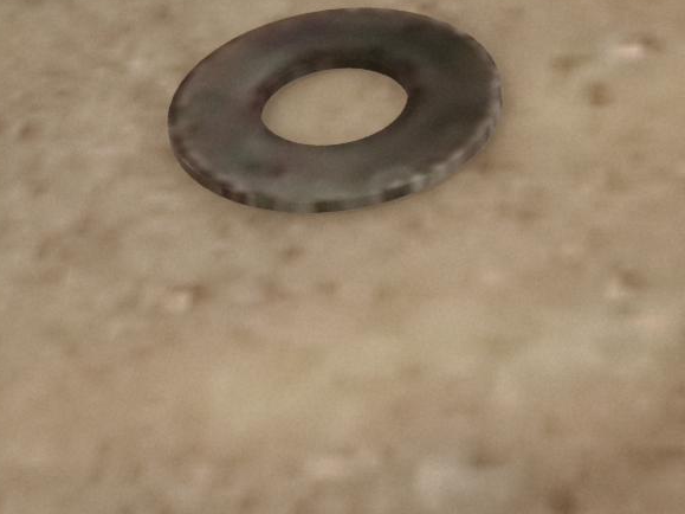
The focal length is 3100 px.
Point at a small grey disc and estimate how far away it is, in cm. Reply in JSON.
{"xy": [421, 143], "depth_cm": 50.5}
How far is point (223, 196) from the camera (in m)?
0.504
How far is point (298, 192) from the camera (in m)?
0.499
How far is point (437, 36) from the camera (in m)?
0.530
